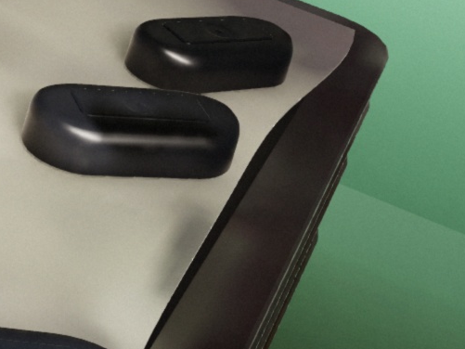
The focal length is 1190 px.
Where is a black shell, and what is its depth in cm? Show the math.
Pixel: (60, 139)
Edge pixels: (23, 125), (238, 139)
Size in pixels = √((238 - 23)² + (139 - 125)²) = 215 px
Actual size ≈ 5.5 cm
Depth = focal length · actual size / size in pixels = 1190 · 5.5 / 215 = 30.4 cm
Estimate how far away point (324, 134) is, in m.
0.352
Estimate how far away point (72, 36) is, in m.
0.360
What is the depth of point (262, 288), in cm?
27.2
